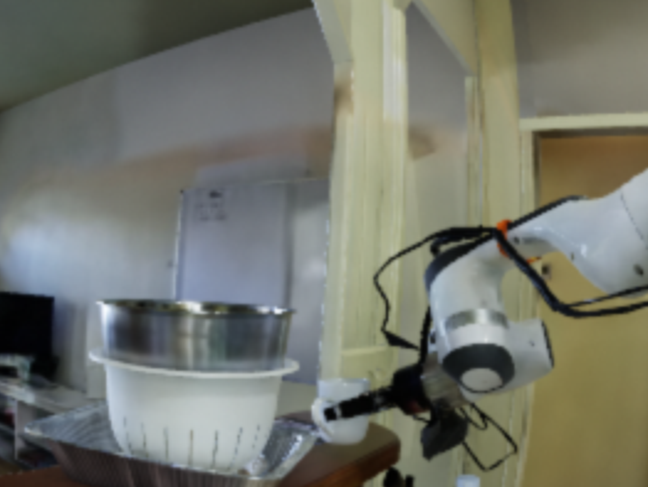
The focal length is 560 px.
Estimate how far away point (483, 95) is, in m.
2.07
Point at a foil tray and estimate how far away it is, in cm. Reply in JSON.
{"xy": [154, 480], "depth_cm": 57.7}
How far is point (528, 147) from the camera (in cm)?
194.4
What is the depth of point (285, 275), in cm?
256.6
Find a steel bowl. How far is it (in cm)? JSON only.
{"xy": [137, 342], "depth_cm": 59.1}
